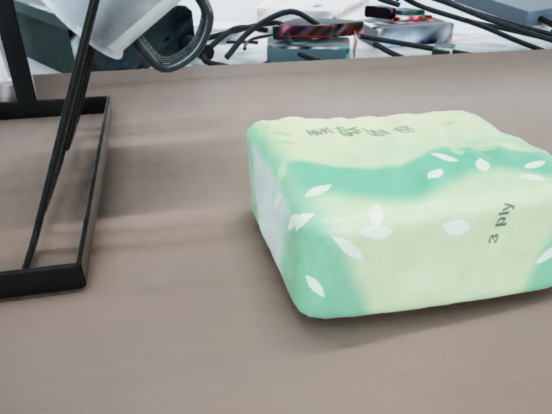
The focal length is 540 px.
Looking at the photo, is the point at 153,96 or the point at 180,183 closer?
the point at 180,183

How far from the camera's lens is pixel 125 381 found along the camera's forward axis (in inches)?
8.00

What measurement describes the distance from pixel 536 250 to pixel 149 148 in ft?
0.849

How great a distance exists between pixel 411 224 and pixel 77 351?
5.50 inches

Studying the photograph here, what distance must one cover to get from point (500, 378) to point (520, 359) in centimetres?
1.5

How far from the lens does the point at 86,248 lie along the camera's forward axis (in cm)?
26.0

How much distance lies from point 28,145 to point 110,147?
0.192 feet

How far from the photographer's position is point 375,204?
0.201 meters

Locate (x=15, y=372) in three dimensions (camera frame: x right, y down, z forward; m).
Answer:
(-0.098, 0.063, 0.207)

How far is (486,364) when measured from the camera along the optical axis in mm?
208

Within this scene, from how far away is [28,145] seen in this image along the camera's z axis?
1.265 feet

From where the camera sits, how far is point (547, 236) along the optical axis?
0.741 feet

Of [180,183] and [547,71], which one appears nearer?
[180,183]

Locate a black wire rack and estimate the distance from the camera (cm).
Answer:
(41, 279), 24.1 cm

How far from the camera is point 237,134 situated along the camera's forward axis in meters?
0.401

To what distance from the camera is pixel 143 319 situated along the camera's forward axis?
23.2 centimetres

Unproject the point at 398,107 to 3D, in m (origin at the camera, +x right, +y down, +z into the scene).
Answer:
(0.104, -0.084, 0.452)

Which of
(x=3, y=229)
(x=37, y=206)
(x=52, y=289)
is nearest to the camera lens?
(x=52, y=289)
